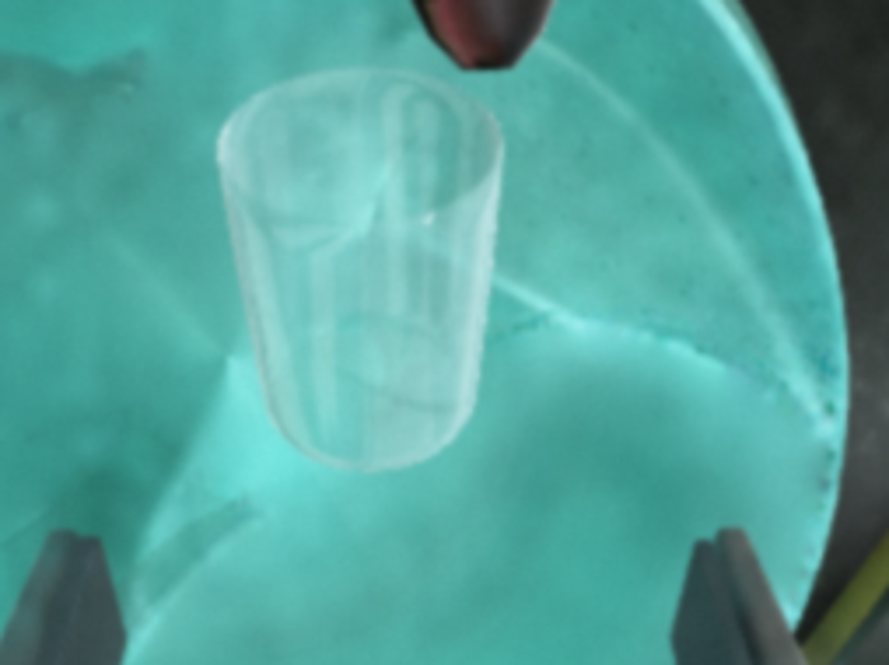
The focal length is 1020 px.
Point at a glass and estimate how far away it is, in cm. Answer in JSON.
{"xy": [393, 239], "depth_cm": 18.0}
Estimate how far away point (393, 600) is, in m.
0.267
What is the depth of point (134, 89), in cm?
22.1
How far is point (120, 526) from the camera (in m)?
0.264
